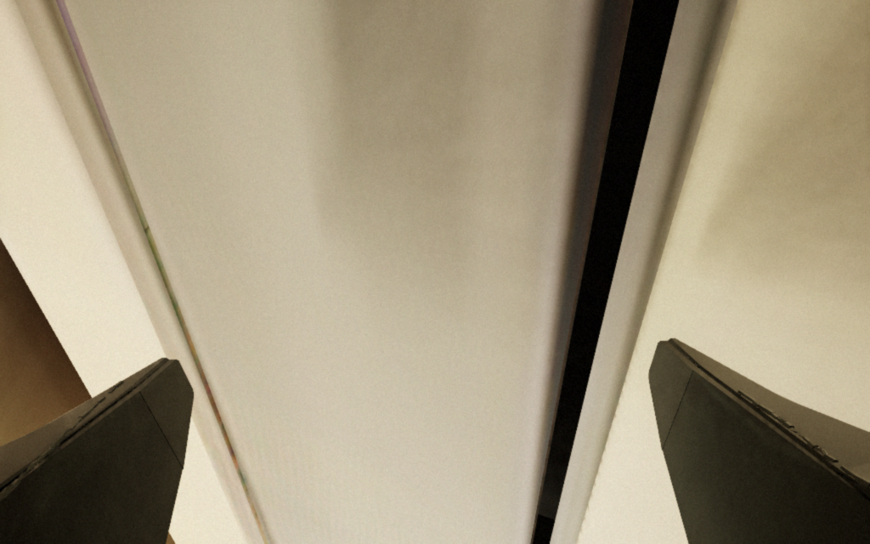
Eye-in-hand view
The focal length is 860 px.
What is the current distance between the fingertips and point (355,427) (m)? Answer: 0.118
Point (267,106): how far in front of the fingers, along the direction the hand points (m)? Answer: 0.050
Tell me whether point (20,173) is left or right of the end effector. Answer: left
How much left-right adjustment before the fingers are lined up with point (267,106) (m)? Count right as positive. Answer: -0.028
How far does the TCP still need to travel forward to reach the level of point (20,173) (m)? Answer: 0.083
